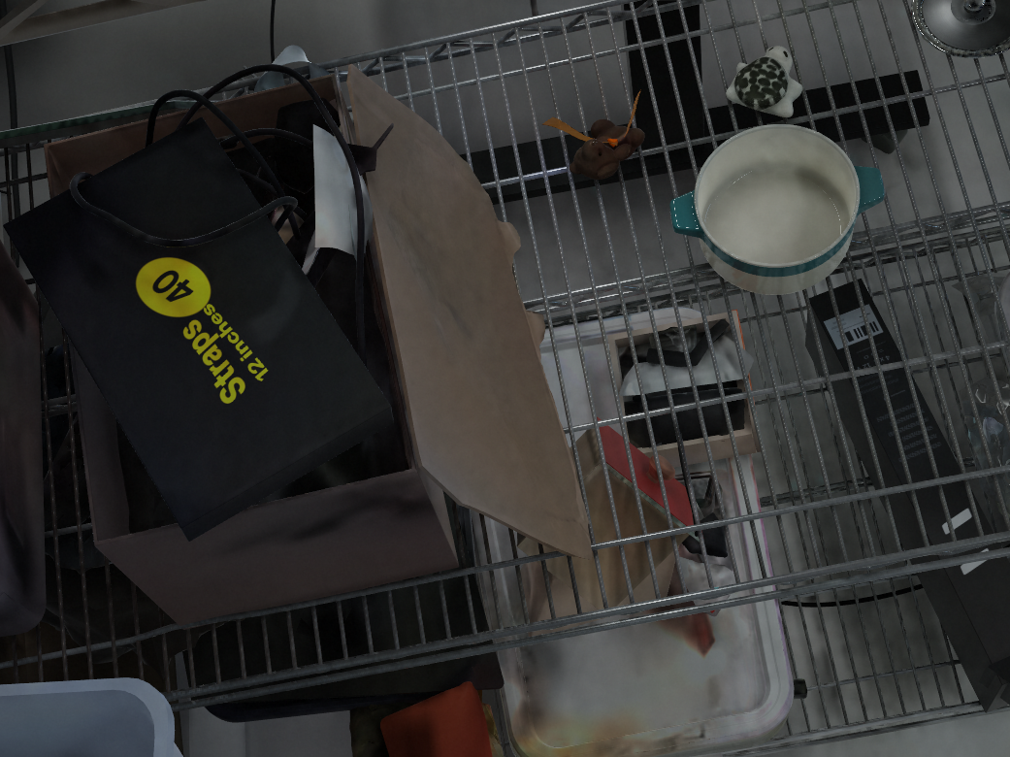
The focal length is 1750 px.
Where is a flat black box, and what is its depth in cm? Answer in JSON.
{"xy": [240, 343], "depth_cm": 115.4}
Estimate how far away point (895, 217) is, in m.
2.171
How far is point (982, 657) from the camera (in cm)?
173.9
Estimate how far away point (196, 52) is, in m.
2.427
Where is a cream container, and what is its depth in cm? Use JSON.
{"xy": [796, 180], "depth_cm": 141.3}
